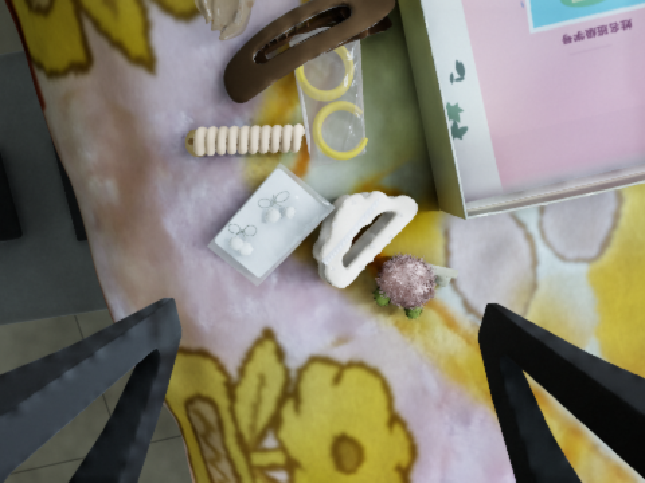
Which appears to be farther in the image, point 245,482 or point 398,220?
point 245,482

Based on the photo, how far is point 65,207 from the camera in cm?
68.4

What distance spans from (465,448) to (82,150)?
1.195 feet

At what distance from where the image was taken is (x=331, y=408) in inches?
11.26

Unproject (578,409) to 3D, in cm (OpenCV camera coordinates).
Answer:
(4.8, 3.1, 7.1)

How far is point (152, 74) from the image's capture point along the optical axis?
0.823 ft

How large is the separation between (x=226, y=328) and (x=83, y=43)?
21.6 centimetres

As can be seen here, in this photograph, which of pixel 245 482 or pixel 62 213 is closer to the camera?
pixel 245 482

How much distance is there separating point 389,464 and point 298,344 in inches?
4.66

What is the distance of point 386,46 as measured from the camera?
25.4 centimetres

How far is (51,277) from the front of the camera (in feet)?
2.307

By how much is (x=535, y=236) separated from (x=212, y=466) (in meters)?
0.310

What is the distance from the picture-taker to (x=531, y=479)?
87 mm

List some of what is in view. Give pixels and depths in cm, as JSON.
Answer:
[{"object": "earring card", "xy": [288, 216], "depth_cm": 24.6}, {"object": "brown oval hair clip", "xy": [258, 75], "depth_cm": 23.0}, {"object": "pink fluffy hair clip", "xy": [414, 279], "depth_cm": 24.9}, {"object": "beige coil hair tie", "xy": [261, 141], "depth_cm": 23.9}]

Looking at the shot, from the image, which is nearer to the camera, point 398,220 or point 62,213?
point 398,220

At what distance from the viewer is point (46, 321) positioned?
0.927 metres

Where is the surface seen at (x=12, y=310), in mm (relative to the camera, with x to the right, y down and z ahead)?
(-560, 125, 715)

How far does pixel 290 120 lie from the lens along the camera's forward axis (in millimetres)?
254
